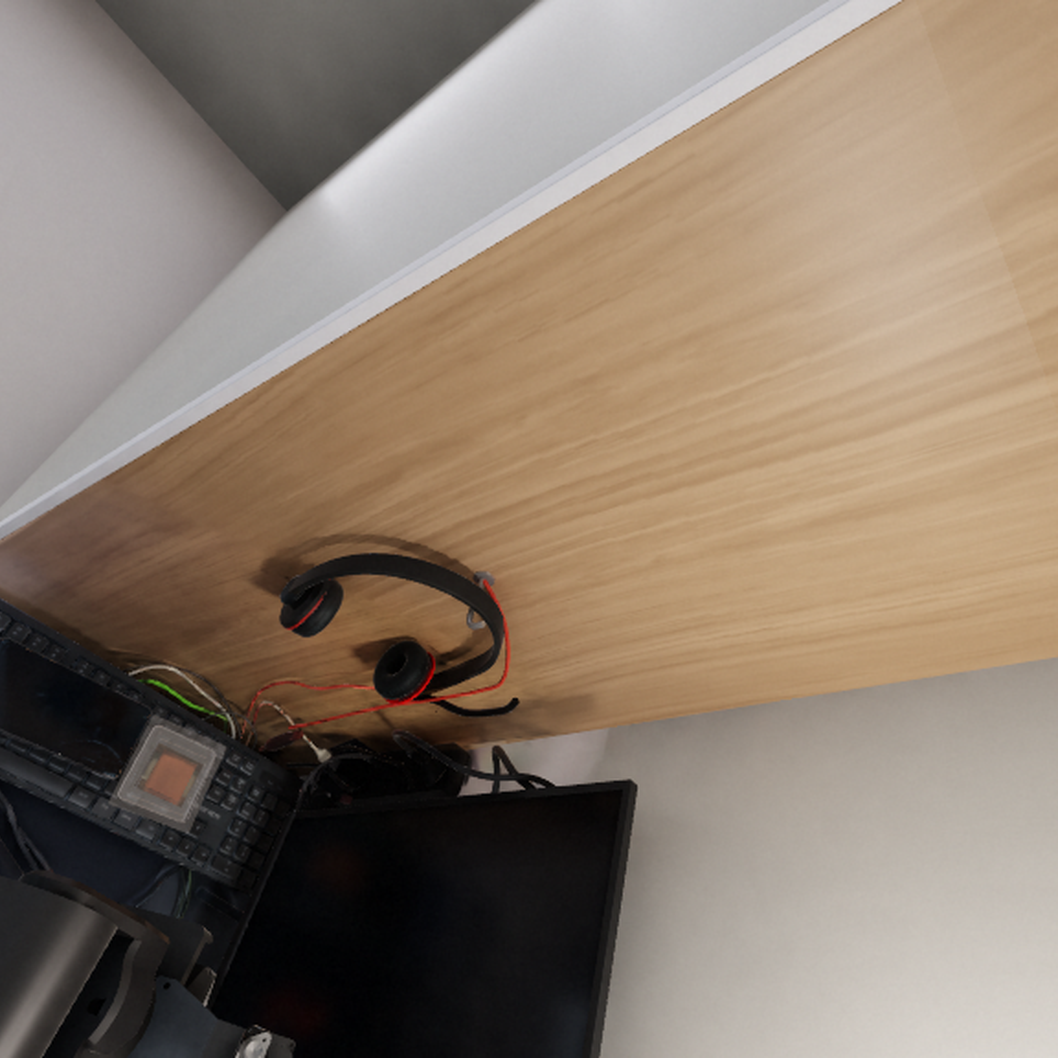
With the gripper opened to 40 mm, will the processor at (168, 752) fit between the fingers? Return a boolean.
False
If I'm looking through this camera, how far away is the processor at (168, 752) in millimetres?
774 mm.
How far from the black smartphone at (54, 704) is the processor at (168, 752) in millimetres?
115 mm.
